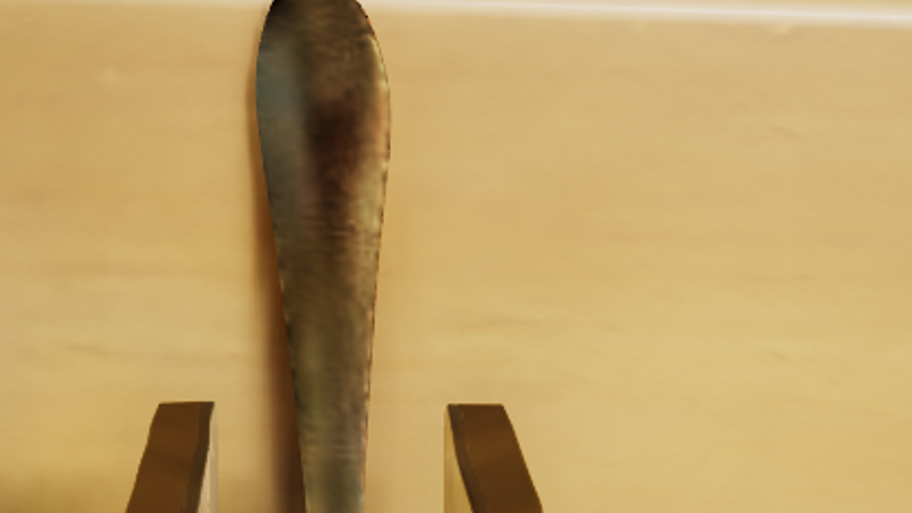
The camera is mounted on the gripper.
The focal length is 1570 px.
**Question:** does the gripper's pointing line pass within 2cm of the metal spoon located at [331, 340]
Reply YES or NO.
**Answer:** YES.

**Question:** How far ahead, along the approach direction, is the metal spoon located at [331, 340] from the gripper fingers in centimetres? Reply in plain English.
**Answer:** For the fingertips to be even with the metal spoon located at [331, 340], the arm must advance 2.3cm.

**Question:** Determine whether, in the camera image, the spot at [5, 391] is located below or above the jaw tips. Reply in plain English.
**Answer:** The spot at [5, 391] appears above the jaw tips in the camera image.

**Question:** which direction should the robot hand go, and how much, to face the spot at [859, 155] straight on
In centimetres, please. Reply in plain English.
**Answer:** Centering the claw on the spot at [859, 155] means moving it 7.2cm to the right and 3.2cm up.

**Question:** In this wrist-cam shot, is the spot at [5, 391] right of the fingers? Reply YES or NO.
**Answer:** NO.

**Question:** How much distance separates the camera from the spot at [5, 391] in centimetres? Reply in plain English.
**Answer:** Relative to the camera, the spot at [5, 391] sits at a depth of 21.4cm.

